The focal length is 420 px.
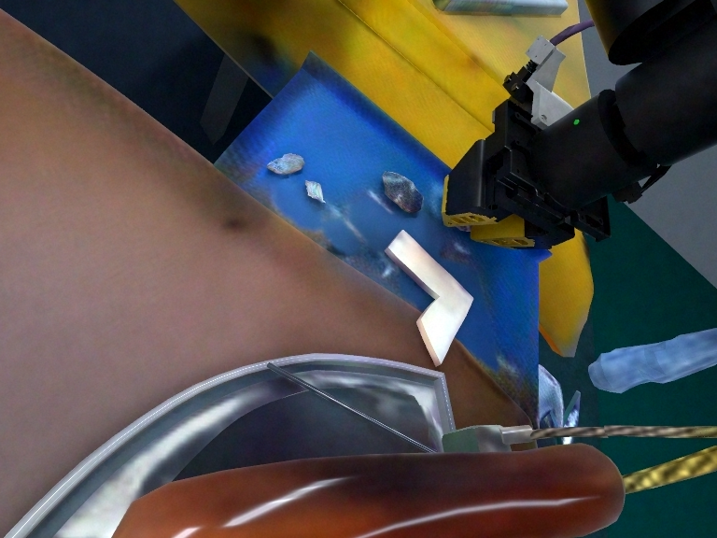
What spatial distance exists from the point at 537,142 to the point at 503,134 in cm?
2.4

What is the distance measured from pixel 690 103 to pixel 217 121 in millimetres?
695

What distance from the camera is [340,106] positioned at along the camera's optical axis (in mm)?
354

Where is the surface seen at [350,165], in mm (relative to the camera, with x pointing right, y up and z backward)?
(-6, 79, -325)

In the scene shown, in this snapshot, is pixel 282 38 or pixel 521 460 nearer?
pixel 521 460

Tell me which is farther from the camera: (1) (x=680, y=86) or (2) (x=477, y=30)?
(2) (x=477, y=30)

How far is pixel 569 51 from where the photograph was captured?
0.678 m

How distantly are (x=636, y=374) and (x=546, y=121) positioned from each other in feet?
0.575

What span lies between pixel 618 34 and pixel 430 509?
9.76 inches

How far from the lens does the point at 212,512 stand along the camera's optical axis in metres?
0.095

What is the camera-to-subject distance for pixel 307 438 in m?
0.172

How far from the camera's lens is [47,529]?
0.140 meters

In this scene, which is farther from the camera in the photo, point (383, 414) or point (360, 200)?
point (360, 200)

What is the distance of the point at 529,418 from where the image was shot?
301 mm

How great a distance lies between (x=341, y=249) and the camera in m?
0.279

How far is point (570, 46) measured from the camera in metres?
0.701

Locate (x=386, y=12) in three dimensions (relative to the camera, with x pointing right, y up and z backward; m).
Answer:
(0.028, 0.259, -0.429)

